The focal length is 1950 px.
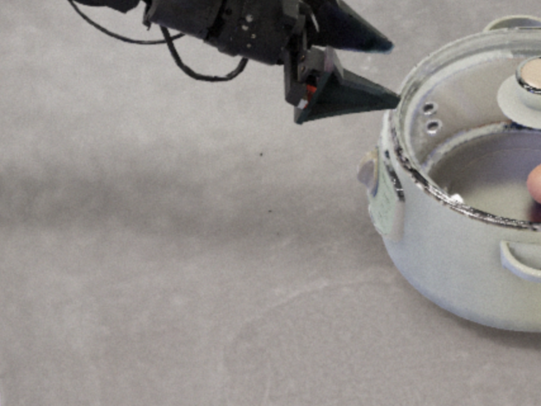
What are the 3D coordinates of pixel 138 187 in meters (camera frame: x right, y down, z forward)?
(-0.117, -0.014, 1.735)

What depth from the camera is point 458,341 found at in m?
1.600

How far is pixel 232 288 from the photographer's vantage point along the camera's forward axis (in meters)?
1.646

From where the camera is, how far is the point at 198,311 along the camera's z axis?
1.629 metres

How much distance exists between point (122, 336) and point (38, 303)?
81 mm

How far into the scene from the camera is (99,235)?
1.693 metres

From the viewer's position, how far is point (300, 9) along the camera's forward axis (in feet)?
4.934

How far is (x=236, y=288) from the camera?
1646 millimetres

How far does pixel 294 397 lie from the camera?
5.121 feet

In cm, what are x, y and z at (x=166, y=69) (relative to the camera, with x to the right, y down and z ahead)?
(-9.8, -12.7, 184.8)

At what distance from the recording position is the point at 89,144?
1776 millimetres

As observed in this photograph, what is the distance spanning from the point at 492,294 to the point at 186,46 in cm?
46.6

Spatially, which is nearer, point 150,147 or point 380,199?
point 380,199

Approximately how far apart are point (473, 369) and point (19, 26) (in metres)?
0.602

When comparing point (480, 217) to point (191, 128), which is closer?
point (480, 217)

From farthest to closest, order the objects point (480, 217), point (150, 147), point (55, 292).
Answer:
point (150, 147), point (55, 292), point (480, 217)

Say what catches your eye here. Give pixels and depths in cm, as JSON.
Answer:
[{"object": "pale green electric pot", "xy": [496, 255], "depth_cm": 152.6}, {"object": "clear glass lid", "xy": [482, 112], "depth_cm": 156.1}]

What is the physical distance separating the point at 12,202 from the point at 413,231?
1.236ft
